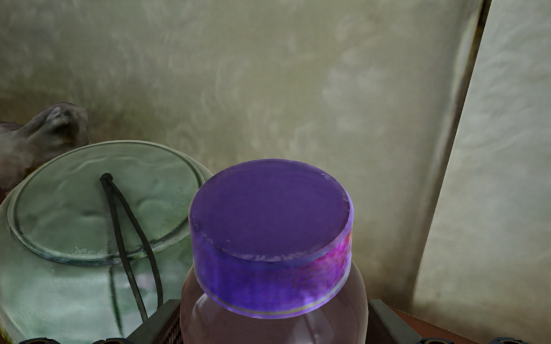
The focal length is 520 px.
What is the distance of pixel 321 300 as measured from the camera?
0.14m

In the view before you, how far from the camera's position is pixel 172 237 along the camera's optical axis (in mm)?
249

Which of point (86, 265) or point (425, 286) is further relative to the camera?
point (425, 286)

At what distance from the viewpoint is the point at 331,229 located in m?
0.14

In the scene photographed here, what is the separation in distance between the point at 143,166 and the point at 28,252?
71 mm

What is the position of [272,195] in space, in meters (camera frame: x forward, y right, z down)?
(0.151, -0.001, 0.007)

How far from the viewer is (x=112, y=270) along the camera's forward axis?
234 millimetres

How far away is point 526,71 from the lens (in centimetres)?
25.4

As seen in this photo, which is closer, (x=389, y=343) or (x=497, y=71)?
(x=389, y=343)

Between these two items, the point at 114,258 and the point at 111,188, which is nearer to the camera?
the point at 114,258

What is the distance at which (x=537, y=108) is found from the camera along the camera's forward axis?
26.2 cm

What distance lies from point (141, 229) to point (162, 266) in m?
0.02

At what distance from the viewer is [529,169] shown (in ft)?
0.92

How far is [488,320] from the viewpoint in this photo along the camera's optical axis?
0.34 meters

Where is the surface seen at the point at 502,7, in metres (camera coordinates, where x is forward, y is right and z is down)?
(0.241, 0.104, -0.076)

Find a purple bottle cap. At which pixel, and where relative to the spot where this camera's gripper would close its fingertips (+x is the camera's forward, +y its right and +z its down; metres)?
[287,217], offset (-0.053, 0.003, -0.045)

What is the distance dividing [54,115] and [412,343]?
302 mm

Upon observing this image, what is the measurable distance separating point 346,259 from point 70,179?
0.18 m
